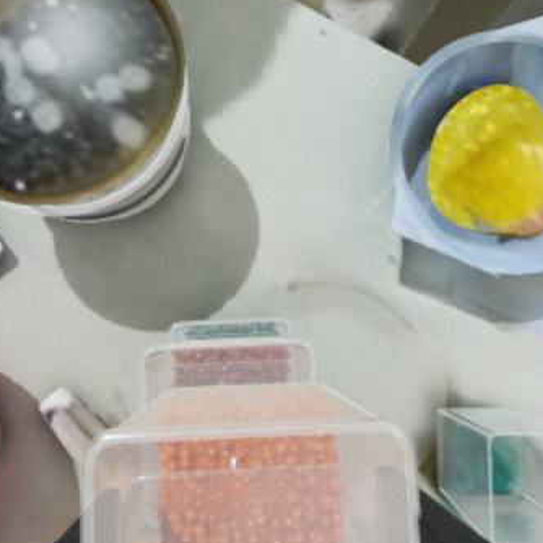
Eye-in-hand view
- In this photo, does the clear box at pixel [508, 477] lie less than 40cm from the point the shot was taken from? True or false?
= true
- Quick one: the surface at [540, 67] or the surface at [5, 31], which is farther out from the camera?
= surface at [540, 67]
- How far off is the gold disc at pixel [52, 75] from whoever took this picture in cm? Round it. Leave out the unit.
= 20
- Tell me how far into the scene the surface at [160, 25] sits, measured from the camera. Measure in cm. Round it. Leave out the unit.
= 21
- Is the surface at [49, 174] out past 38cm from the camera? True or false?
= false
- Estimate depth: the surface at [399, 184]. Measure in cm. Round it. Leave out the unit.
= 25
- Quick check: how far is the clear box at pixel [508, 477] from the gold disc at pixel [52, 75] in cm? Round it. Leave out the unit.
= 28
